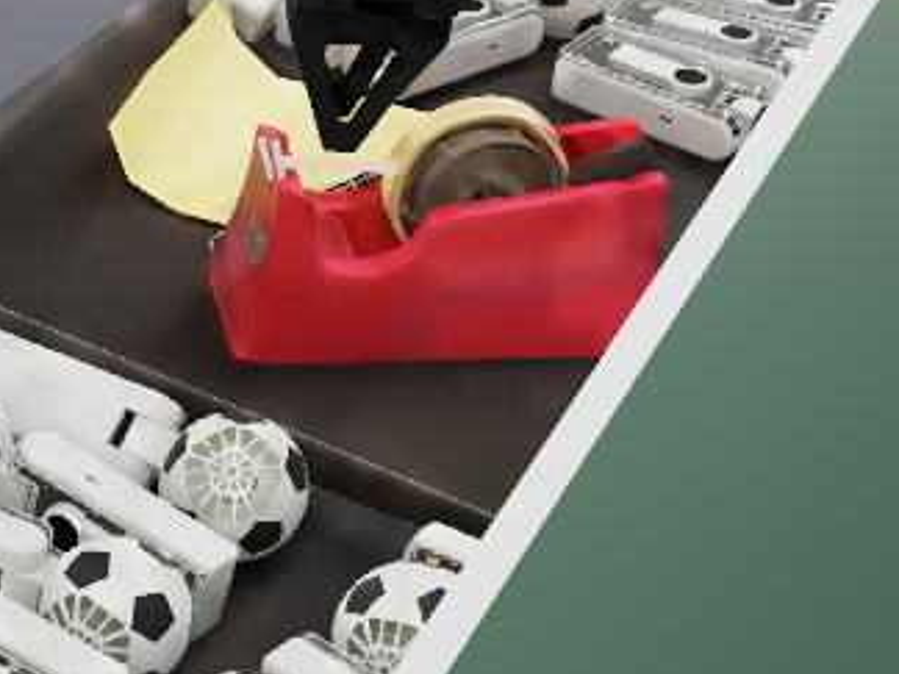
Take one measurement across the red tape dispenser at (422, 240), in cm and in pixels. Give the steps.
Actual size ≈ 20.9 cm
Edge pixels: (216, 245), (662, 236)
Size in pixels = √((662 - 216)² + (245 - 236)²) = 446 px
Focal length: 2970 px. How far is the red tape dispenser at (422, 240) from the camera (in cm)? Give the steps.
Distance from the camera = focal length · actual size / size in pixels = 2970 · 20.9 / 446 = 139.2 cm
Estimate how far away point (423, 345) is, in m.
1.404
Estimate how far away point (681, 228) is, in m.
1.509
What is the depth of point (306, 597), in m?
1.281
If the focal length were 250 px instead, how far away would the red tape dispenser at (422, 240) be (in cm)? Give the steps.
Distance from the camera = focal length · actual size / size in pixels = 250 · 20.9 / 446 = 11.7 cm
